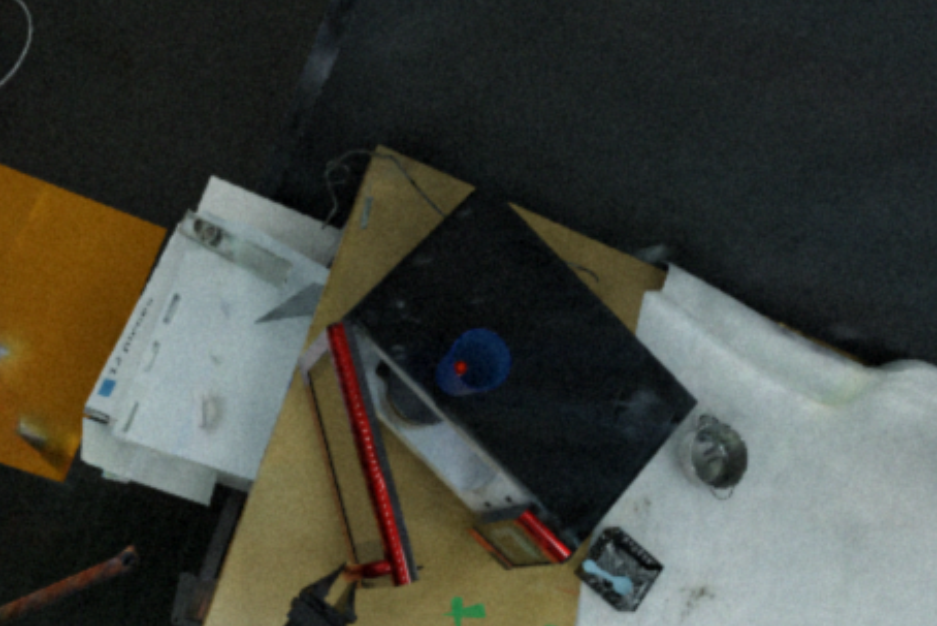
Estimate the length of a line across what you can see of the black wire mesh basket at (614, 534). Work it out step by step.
Physical size ≈ 11.2 cm
Edge pixels: (598, 594), (640, 545)
Apparent size = sqrt((640 - 598)^2 + (594 - 545)^2) = 65 px
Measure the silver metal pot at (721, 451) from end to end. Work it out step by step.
Physical size ≈ 13.2 cm
Edge pixels: (695, 486), (732, 427)
Apparent size = sqrt((732 - 695)^2 + (486 - 427)^2) = 70 px
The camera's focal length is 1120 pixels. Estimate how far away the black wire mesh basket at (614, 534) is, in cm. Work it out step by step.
Distance = focal length * physical size / apparent size = 1120 * 11.2 / 65 = 193.0 cm
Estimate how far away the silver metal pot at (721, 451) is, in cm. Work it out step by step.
Distance = focal length * physical size / apparent size = 1120 * 13.2 / 70 = 211.2 cm
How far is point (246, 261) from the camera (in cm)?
208.8
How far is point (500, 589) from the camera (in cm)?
188.9
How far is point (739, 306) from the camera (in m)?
2.069
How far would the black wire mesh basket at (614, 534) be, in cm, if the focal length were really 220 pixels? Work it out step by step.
Distance = focal length * physical size / apparent size = 220 * 11.2 / 65 = 37.9 cm
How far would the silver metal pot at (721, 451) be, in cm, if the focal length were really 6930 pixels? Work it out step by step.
Distance = focal length * physical size / apparent size = 6930 * 13.2 / 70 = 1306.8 cm
